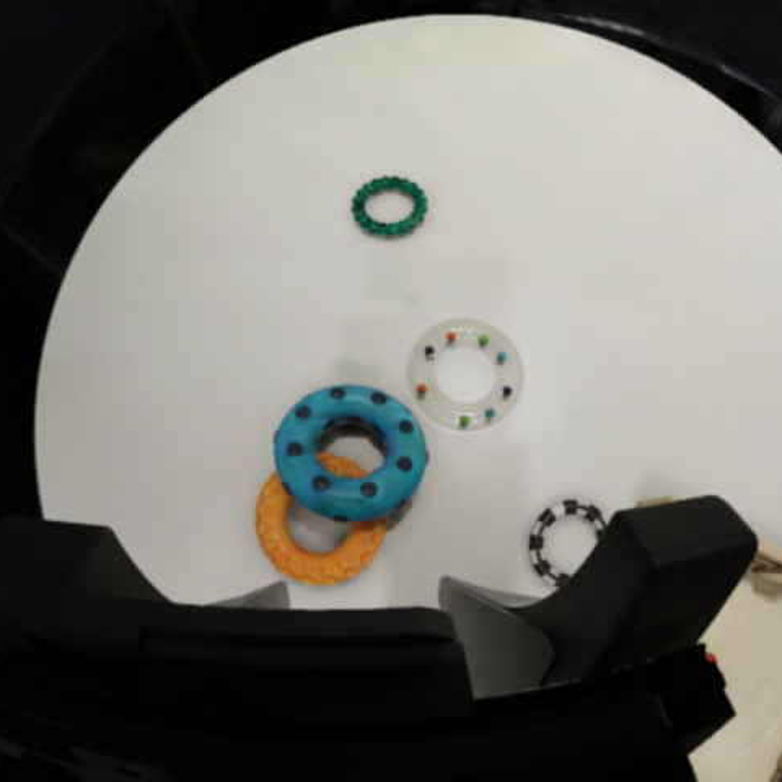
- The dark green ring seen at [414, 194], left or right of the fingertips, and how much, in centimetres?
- 5.0 centimetres to the right.
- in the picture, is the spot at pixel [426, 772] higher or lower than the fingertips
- Lower.
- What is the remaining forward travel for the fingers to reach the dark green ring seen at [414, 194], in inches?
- 11.6 inches.
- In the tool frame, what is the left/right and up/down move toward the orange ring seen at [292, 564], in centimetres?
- 4.2 centimetres to the left and 9.2 centimetres down.
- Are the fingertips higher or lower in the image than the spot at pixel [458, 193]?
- Lower.
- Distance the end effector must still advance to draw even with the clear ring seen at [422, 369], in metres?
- 0.175 metres.
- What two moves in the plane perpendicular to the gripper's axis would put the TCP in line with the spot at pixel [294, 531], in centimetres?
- 4.5 centimetres to the left and 9.4 centimetres down.
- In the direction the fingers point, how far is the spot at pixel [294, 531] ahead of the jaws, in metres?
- 0.129 metres.
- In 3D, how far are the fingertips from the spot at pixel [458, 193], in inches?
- 13.3 inches.
